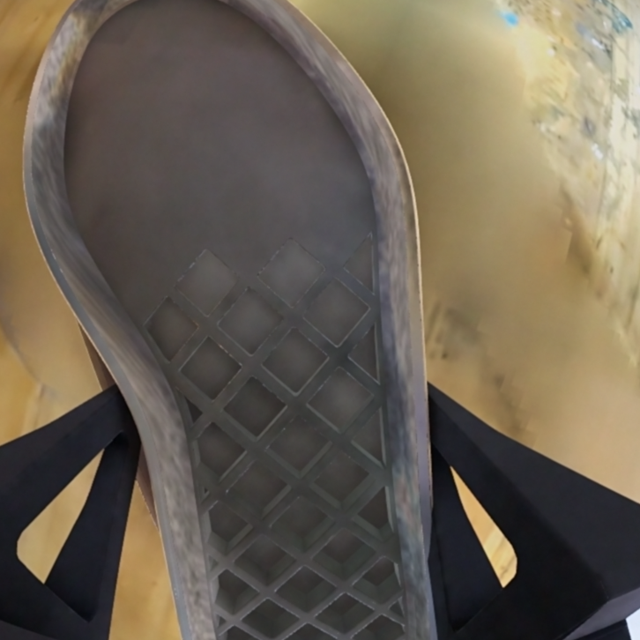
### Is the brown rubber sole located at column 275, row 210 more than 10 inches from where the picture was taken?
no

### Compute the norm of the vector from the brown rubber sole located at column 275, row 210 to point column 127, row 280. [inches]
1.7

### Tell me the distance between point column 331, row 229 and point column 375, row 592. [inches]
4.0

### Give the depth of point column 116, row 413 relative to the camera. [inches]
3.6

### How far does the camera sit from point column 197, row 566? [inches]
3.9

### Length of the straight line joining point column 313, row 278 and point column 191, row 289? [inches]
1.2

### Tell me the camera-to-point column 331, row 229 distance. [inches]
4.1

